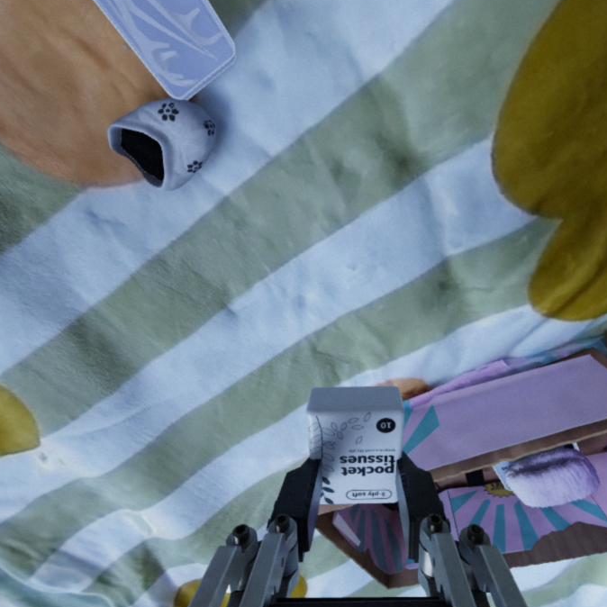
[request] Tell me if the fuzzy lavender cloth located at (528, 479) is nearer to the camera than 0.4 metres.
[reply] Yes.
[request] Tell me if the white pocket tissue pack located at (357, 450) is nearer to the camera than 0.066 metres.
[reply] No.
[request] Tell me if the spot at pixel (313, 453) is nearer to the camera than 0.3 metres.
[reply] Yes.
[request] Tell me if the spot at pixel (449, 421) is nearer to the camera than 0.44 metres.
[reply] Yes.
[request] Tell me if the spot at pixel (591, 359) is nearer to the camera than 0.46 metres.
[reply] Yes.
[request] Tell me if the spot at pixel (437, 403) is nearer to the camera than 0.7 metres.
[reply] Yes.
